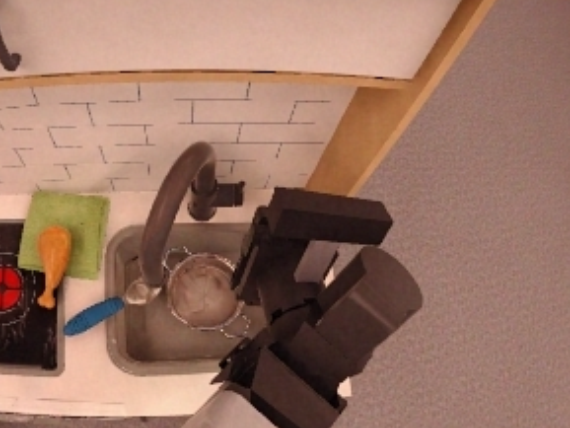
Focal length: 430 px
Given 16cm, is the tap spout @ (x=170, y=192) nearer the camera than that?
(A) Yes (B) No
(B) No
Farther one, the spot at pixel (x=373, y=393) or the drumstick @ (x=54, y=239)?
(A) the drumstick @ (x=54, y=239) (B) the spot at pixel (x=373, y=393)
(B) the spot at pixel (x=373, y=393)
the pan @ (x=184, y=288) or the blue handled spoon @ (x=79, y=322) nearer to camera
(A) the blue handled spoon (B) the pan
(A) the blue handled spoon
Report the depth value at the spot at pixel (x=269, y=42).
(A) 13cm (B) 24cm
(B) 24cm
what's the real distance the spot at pixel (x=174, y=66) to the spot at pixel (x=269, y=42)
(A) 9cm (B) 6cm
(B) 6cm
How far away does the spot at pixel (x=462, y=152) sit from the point where this was shot?
(A) 297cm (B) 154cm (C) 79cm (D) 41cm
(B) 154cm
